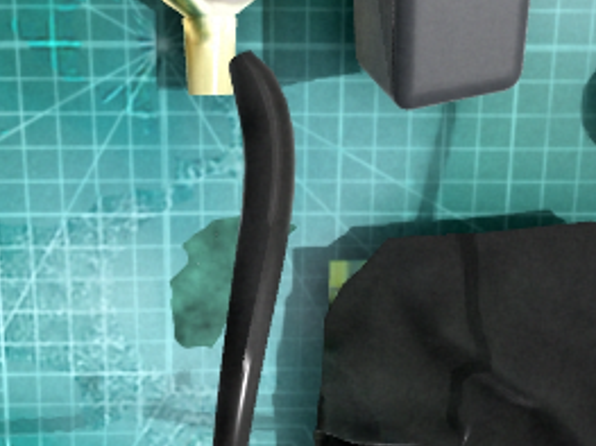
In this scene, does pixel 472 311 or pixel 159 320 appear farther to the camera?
pixel 159 320

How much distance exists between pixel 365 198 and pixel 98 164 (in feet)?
0.25

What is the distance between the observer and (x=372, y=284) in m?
0.32

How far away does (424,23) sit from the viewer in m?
0.26

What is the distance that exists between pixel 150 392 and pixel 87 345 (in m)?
0.03

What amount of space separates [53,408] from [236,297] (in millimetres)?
231

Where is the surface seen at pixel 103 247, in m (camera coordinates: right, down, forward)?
(-0.057, 0.007, 0.334)

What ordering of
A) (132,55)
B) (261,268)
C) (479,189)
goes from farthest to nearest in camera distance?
(479,189) → (132,55) → (261,268)

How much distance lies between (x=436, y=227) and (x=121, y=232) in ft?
0.30

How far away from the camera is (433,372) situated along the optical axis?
328mm

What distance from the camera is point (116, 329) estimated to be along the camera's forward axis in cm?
34.2

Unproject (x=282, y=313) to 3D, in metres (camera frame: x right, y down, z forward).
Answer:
(-0.005, 0.027, 0.346)

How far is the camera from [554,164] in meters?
0.34

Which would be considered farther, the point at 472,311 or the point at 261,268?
the point at 472,311

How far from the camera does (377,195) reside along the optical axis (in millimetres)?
337

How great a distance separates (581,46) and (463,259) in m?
0.07

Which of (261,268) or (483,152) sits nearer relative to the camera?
(261,268)

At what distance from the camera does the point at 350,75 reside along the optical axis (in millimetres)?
325

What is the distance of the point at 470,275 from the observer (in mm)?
322

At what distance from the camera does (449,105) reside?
33.1 centimetres

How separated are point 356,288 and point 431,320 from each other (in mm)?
22

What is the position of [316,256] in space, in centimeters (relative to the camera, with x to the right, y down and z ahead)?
(0.5, 1.0, 34.1)

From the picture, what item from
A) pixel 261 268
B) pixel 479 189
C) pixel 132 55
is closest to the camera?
pixel 261 268
